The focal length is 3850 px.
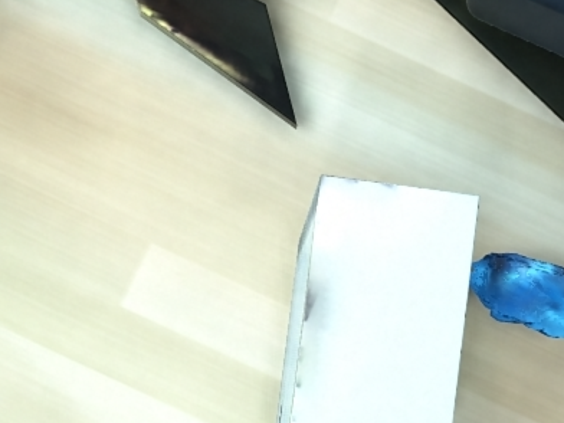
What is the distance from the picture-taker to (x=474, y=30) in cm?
148.7

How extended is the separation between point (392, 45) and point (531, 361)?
134 millimetres

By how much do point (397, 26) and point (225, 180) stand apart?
9.0 centimetres

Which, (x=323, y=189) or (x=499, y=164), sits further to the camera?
(x=499, y=164)

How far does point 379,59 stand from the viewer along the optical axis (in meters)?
1.489

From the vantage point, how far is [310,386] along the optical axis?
130.8 centimetres

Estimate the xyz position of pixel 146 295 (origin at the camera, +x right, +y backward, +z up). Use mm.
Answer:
(-52, -1471, -32)

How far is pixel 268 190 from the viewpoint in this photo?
1479 millimetres

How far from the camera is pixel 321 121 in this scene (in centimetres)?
148.4

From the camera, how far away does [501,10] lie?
1.451m

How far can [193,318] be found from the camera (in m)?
1.470

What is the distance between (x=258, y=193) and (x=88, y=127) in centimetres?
7.0

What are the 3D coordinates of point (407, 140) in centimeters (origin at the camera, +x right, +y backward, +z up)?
(4.9, -148.4, 2.7)

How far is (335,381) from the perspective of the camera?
1309 millimetres

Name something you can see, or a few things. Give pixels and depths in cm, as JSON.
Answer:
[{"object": "white carton", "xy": [413, 243], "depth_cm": 131.6}]

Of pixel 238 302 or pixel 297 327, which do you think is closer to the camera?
pixel 297 327

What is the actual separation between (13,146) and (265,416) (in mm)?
142

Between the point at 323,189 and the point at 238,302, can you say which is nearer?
the point at 323,189
